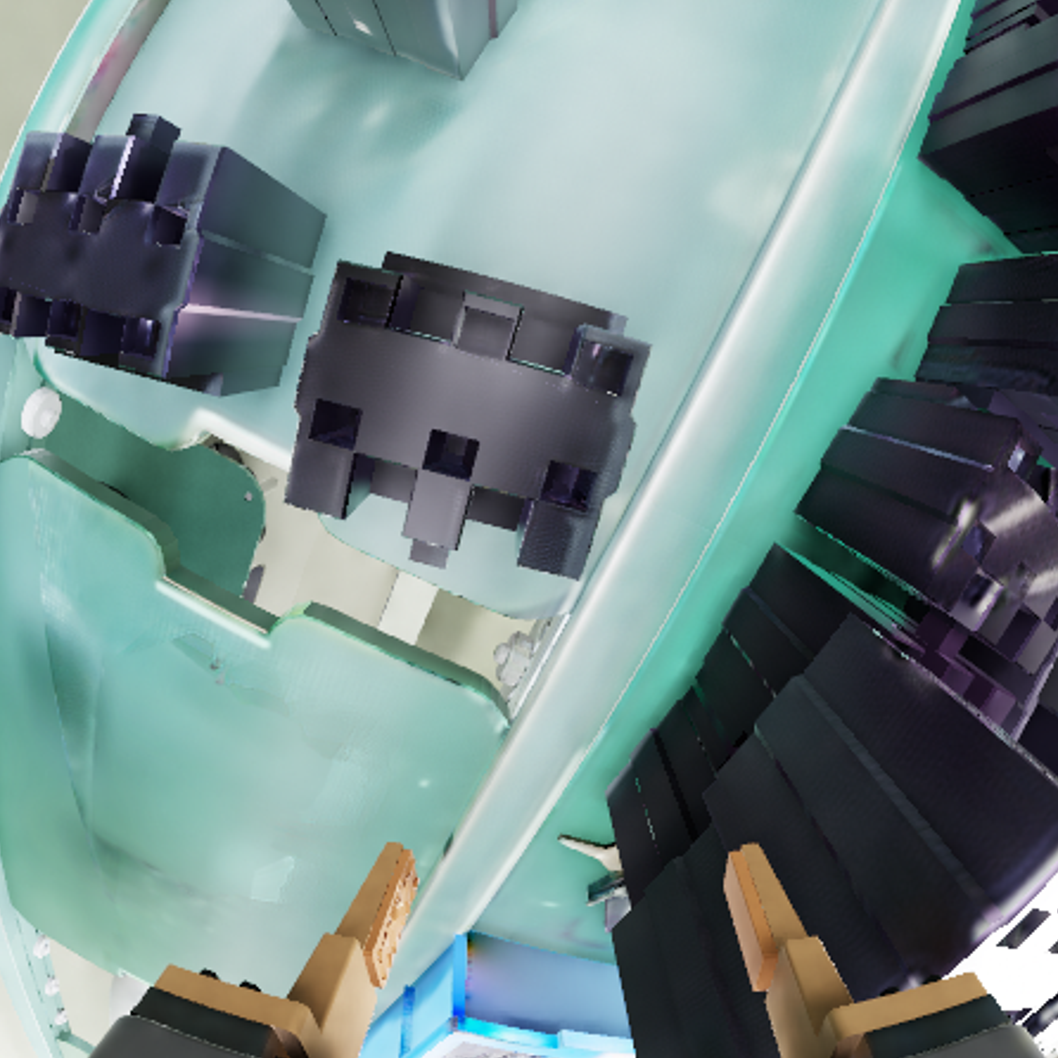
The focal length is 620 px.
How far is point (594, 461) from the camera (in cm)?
19.7
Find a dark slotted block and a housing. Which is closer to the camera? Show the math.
Dark slotted block: pixel (423, 354), depth ≈ 18.4 cm
Housing: pixel (1021, 164), depth ≈ 24.0 cm
Compare the depths: 18.4 < 24.0
Closer to the camera: dark slotted block
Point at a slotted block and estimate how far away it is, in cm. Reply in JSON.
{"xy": [226, 271], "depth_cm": 19.2}
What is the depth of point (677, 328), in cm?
31.5
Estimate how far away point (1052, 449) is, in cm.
27.1
